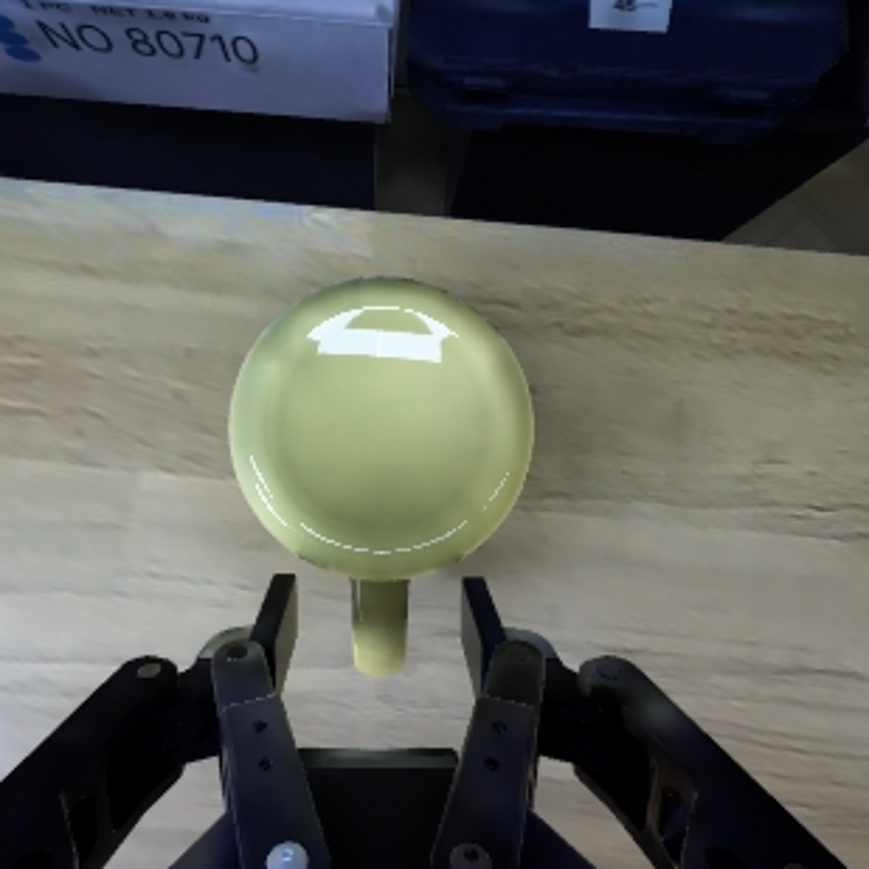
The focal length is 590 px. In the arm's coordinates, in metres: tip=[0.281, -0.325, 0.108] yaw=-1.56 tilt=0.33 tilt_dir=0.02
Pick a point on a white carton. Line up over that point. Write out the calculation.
White carton: pixel (243, 7)
Spot straight below the gripper: (378, 579)
Offset right in the image ≈ -0.095 m
Offset up in the image ≈ 0.368 m
Image right, in the arm's axes = (cos(yaw), sin(yaw)) = (cos(-1.56), sin(-1.56)) = (0.011, -1.000)
Image up, in the arm's axes = (-sin(yaw), cos(yaw)) = (1.000, 0.011)
Move = offset right × image right + offset up × image up = -0.095 × (0.011, -1.000) + 0.368 × (1.000, 0.011) = (0.367, 0.099) m
New position = tip + move = (0.281, -0.325) + (0.367, 0.099) = (0.648, -0.226) m
Length of the move = √(0.367² + 0.099²) = 0.380 m
Lined up before moving (within 0.02 m)? 0.380 ≥ 0.02, so no
